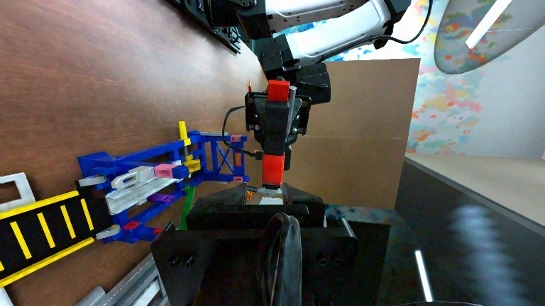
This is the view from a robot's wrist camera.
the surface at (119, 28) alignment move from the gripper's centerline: Left 207 millimeters / up 177 millimeters.
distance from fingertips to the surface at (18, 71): 256 millimeters.
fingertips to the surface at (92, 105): Left 218 millimeters / up 79 millimeters / forward 65 millimeters.
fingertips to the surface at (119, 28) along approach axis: 130 millimeters.
